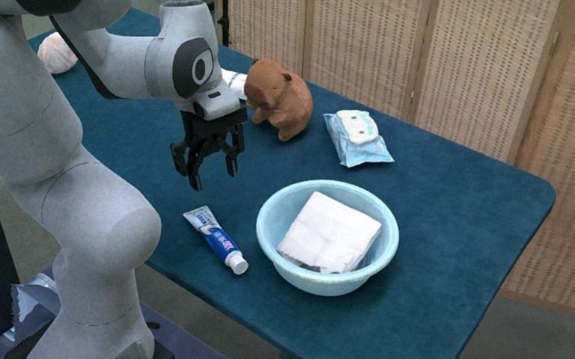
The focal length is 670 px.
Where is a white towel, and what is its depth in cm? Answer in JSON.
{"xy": [329, 230], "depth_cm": 127.5}
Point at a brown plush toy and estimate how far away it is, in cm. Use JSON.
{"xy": [274, 84], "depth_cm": 146.1}
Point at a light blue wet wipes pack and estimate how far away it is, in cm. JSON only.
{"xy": [353, 137], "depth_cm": 150.2}
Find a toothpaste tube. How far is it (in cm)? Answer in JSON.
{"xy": [224, 244], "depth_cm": 126.1}
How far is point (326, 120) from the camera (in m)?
1.613
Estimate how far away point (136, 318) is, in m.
1.016
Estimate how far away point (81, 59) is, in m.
0.986
